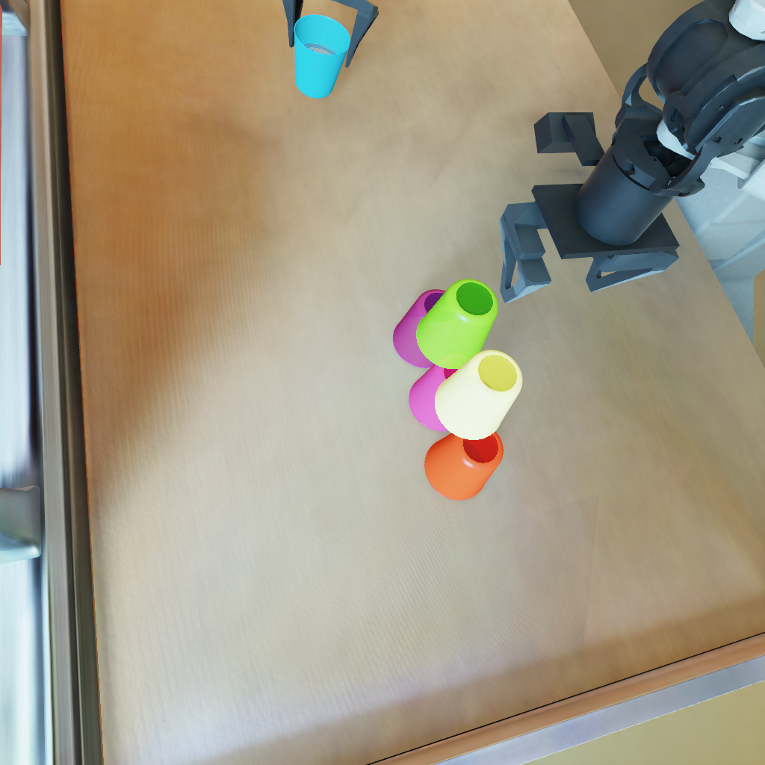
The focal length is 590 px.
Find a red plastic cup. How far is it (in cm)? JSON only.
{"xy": [448, 464], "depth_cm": 63.0}
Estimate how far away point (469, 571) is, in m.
0.64
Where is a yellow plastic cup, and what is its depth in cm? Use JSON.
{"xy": [464, 394], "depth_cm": 56.8}
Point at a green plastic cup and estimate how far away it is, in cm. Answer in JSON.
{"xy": [450, 340], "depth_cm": 60.8}
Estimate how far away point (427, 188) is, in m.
0.87
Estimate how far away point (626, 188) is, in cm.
39.2
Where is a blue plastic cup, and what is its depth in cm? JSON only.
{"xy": [317, 40], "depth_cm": 83.3}
